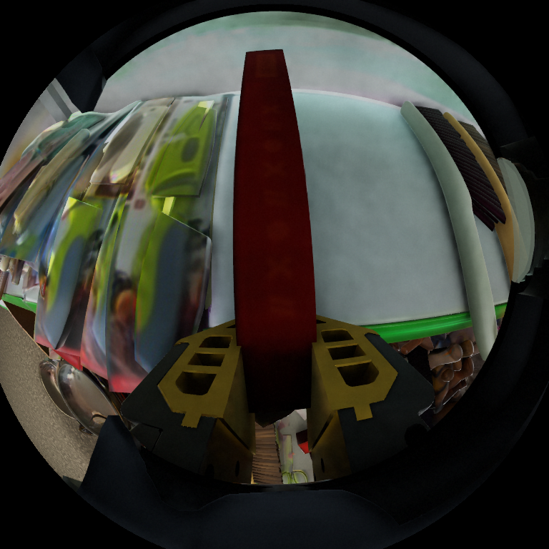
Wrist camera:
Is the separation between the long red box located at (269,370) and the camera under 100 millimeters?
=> Yes
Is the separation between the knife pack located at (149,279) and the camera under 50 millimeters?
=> No
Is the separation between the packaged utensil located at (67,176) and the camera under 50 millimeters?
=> No
